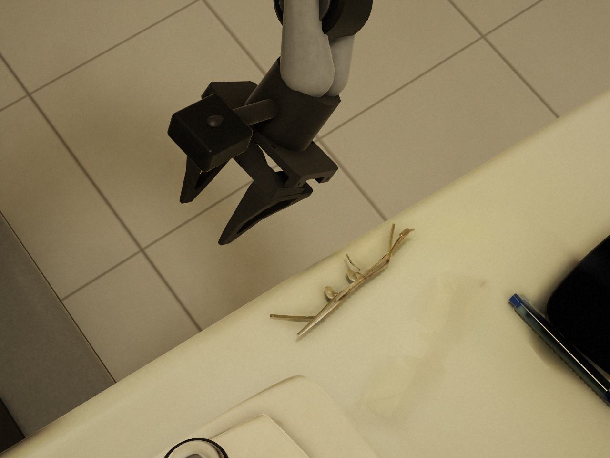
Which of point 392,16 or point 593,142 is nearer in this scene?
point 593,142

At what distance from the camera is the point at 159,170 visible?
1.828 meters

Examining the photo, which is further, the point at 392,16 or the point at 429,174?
the point at 392,16

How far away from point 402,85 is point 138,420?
3.953 feet

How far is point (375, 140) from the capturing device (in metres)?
1.873

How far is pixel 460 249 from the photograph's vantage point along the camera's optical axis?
895mm

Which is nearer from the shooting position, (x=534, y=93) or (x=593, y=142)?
(x=593, y=142)

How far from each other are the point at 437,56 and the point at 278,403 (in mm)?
1323

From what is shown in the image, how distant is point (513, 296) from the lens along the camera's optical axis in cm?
87.0

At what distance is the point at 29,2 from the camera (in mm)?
1953

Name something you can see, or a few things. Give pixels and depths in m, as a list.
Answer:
- pen (568, 352): 0.853 m

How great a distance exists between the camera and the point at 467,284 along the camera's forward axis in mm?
883

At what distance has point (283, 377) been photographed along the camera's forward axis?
2.765 feet

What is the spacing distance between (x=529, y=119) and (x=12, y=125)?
0.886 meters

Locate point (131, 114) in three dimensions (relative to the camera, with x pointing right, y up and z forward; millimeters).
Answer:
(-297, 195, 1869)

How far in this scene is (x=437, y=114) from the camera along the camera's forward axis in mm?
1900

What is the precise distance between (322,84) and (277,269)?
1004 mm

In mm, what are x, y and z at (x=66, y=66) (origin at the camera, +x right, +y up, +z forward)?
(-414, 282, 1902)
